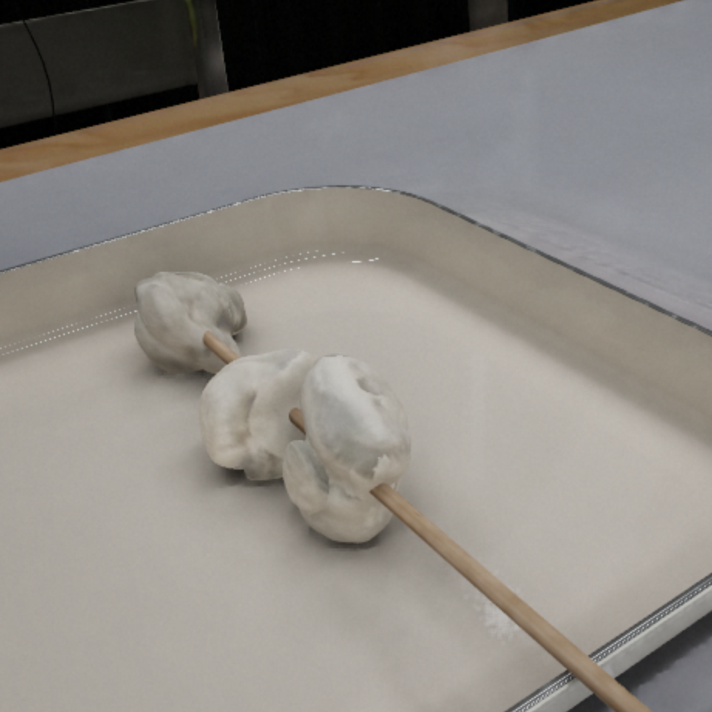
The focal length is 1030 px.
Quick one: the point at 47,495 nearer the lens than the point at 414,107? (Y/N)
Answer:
Y
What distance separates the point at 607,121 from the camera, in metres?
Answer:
~0.333 meters
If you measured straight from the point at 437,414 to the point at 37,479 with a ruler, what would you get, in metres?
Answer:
~0.070 meters
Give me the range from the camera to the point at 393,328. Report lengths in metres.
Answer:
~0.217 meters
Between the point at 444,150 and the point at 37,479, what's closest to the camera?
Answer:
The point at 37,479
